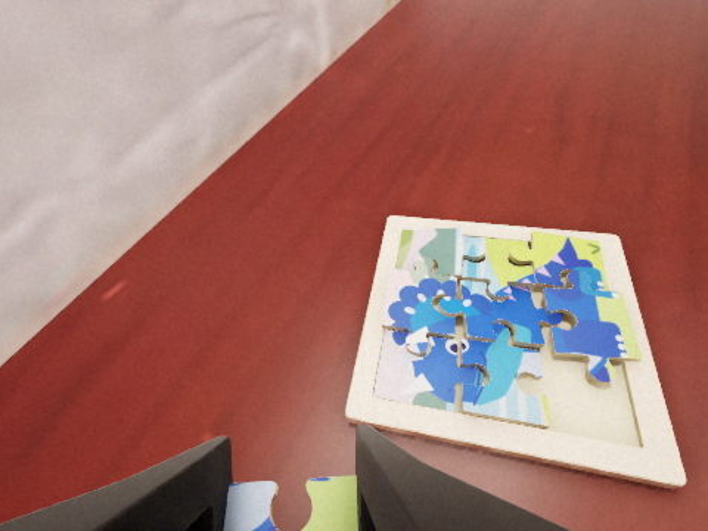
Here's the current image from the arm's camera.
What distance is the cream puzzle board seen at x=633, y=413 from the camera at, in centimetres?
I'd say 15 cm.
Please determine whether the surface at x=546, y=320 is closer to the camera than the surface at x=516, y=157.
Yes
Say whether the surface at x=633, y=456 is located less than 6.4 cm from the camera that shot this.
No
From where this photo was taken, how far away is the surface at x=639, y=332, in centimetres?
Close to 16 cm.
If I'm looking through this camera, how far away is the surface at x=474, y=338, in centimetres?
It's roughly 16 cm from the lens.
So how far away from us is the surface at x=282, y=272 in this picture, in centimetres?
Around 20 cm.
